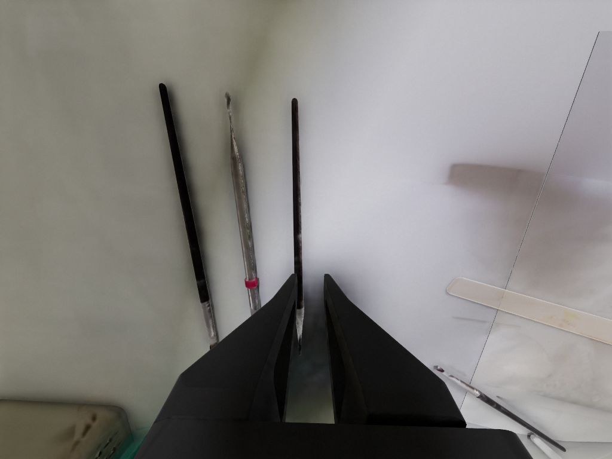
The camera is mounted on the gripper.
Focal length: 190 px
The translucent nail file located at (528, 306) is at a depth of 12.7 centimetres.
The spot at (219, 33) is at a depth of 8.9 centimetres.
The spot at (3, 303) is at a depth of 13.6 centimetres.
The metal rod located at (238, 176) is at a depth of 10.2 centimetres.
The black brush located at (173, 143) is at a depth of 10.0 centimetres.
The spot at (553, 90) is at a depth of 9.5 centimetres.
